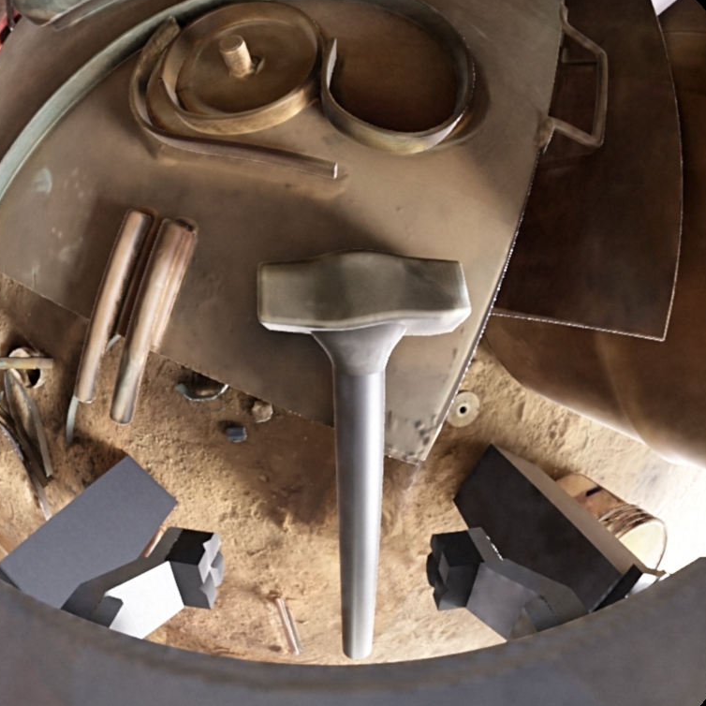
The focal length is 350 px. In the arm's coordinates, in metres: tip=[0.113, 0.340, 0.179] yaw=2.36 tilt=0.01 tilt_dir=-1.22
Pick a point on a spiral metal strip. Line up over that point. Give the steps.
Spiral metal strip: pixel (237, 125)
Going straight down, the gripper lands at: (329, 425)
Offset right in the picture ≈ -0.052 m
Offset up in the picture ≈ 0.172 m
Picture right, in the arm's axes = (cos(yaw), sin(yaw)) = (cos(2.36), sin(2.36)) = (-0.710, 0.704)
Picture up, in the arm's axes = (-sin(yaw), cos(yaw)) = (-0.704, -0.710)
Move = offset right * picture right + offset up * picture up = -0.052 * (-0.710, 0.704) + 0.172 * (-0.704, -0.710) = (-0.084, -0.159) m
Goal = tip + move = (0.113, 0.340) + (-0.084, -0.159) = (0.029, 0.181) m
Length of the move = sqrt((-0.084)^2 + (-0.159)^2) = 0.180 m
Lined up before moving (within 0.02 m)? 0.180 >= 0.02, so no
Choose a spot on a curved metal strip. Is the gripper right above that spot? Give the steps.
Curved metal strip: pixel (107, 57)
Going straight down, the gripper lands at: (329, 425)
Offset right in the picture ≈ -0.158 m
Offset up in the picture ≈ 0.256 m
Picture right, in the arm's axes = (cos(yaw), sin(yaw)) = (cos(2.36), sin(2.36)) = (-0.710, 0.704)
Picture up, in the arm's axes = (-sin(yaw), cos(yaw)) = (-0.704, -0.710)
Move = offset right * picture right + offset up * picture up = -0.158 * (-0.710, 0.704) + 0.256 * (-0.704, -0.710) = (-0.068, -0.293) m
Goal = tip + move = (0.113, 0.340) + (-0.068, -0.293) = (0.045, 0.047) m
Length of the move = sqrt((-0.068)^2 + (-0.293)^2) = 0.301 m
Lined up (within 0.02 m)? 0.301 >= 0.02, so no
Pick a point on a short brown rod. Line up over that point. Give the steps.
Short brown rod: pixel (89, 382)
Going straight down, the gripper lands at: (329, 425)
Offset right in the picture ≈ -0.151 m
Offset up in the picture ≈ 0.025 m
Picture right, in the arm's axes = (cos(yaw), sin(yaw)) = (cos(2.36), sin(2.36)) = (-0.710, 0.704)
Picture up, in the arm's axes = (-sin(yaw), cos(yaw)) = (-0.704, -0.710)
Move = offset right * picture right + offset up * picture up = -0.151 * (-0.710, 0.704) + 0.025 * (-0.704, -0.710) = (0.090, -0.124) m
Goal = tip + move = (0.113, 0.340) + (0.090, -0.124) = (0.203, 0.216) m
Length of the move = sqrt(0.090^2 + (-0.124)^2) = 0.153 m
Lined up before moving (within 0.02 m)? 0.153 >= 0.02, so no
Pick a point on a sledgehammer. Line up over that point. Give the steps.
Sledgehammer: pixel (348, 304)
Going straight down, the gripper lands at: (329, 425)
Offset right in the picture ≈ 0.008 m
Offset up in the picture ≈ 0.069 m
Picture right, in the arm's axes = (cos(yaw), sin(yaw)) = (cos(2.36), sin(2.36)) = (-0.710, 0.704)
Picture up, in the arm's axes = (-sin(yaw), cos(yaw)) = (-0.704, -0.710)
Move = offset right * picture right + offset up * picture up = 0.008 * (-0.710, 0.704) + 0.069 * (-0.704, -0.710) = (-0.054, -0.043) m
Goal = tip + move = (0.113, 0.340) + (-0.054, -0.043) = (0.059, 0.297) m
Length of the move = sqrt((-0.054)^2 + (-0.043)^2) = 0.069 m
Lined up before moving (within 0.02 m)? 0.069 >= 0.02, so no
